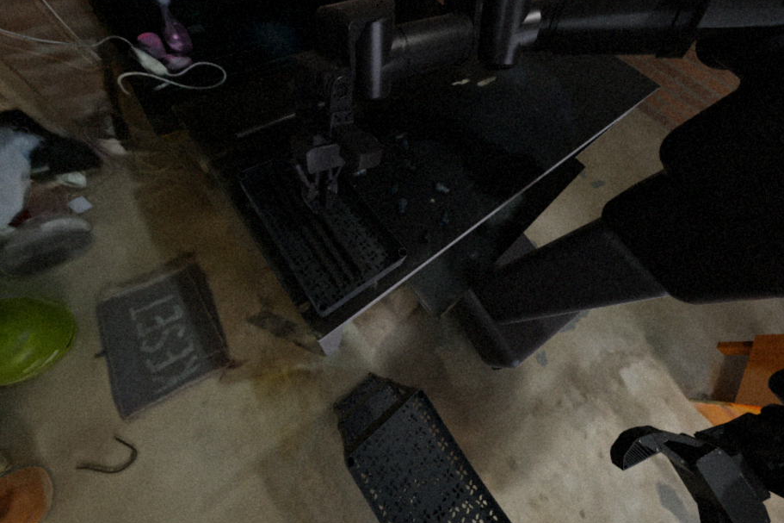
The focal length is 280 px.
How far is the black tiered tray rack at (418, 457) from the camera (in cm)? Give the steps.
Real span ≈ 19.6 cm
Opposite edges: (375, 514), (464, 454)
Apparent span = √((464 - 375)² + (514 - 454)²) = 107 px
Depth = focal length × real span / apparent span = 280 × 19.6 / 107 = 51.3 cm
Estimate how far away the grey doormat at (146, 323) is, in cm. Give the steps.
Real span ≈ 44.7 cm
Opposite edges: (130, 288), (178, 390)
Apparent span = √((178 - 130)² + (390 - 288)²) = 113 px
Depth = focal length × real span / apparent span = 280 × 44.7 / 113 = 110.8 cm
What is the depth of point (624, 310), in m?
1.427
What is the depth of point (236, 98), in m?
0.694
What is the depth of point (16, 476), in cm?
76.8
